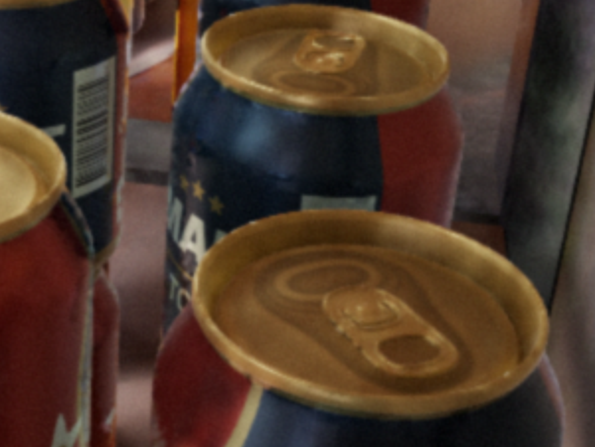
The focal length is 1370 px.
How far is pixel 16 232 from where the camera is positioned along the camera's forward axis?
22.6 cm

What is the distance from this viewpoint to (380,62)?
30.6 cm

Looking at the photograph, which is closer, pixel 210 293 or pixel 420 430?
pixel 420 430

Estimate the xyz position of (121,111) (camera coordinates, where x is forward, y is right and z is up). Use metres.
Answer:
(0.351, -0.045, 0.029)

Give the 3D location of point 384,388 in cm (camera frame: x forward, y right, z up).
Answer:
(19.9, 1.2, -2.4)

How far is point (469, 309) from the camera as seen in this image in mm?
220

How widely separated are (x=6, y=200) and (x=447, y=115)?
0.104 m

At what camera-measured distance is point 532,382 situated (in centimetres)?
20.7

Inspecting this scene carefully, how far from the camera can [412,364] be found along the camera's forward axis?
20.3 centimetres

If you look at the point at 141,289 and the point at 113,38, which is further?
the point at 141,289

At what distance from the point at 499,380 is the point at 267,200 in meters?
0.097

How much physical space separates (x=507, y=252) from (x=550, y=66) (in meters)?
0.080

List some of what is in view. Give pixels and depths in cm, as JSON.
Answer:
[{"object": "red blue can", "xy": [390, 392], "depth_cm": 19.9}]

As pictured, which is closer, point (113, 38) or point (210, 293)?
point (210, 293)

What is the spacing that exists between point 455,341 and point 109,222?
0.167 meters

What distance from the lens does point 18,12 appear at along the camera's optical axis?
0.318m

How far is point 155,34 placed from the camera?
786mm

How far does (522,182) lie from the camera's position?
60.6cm
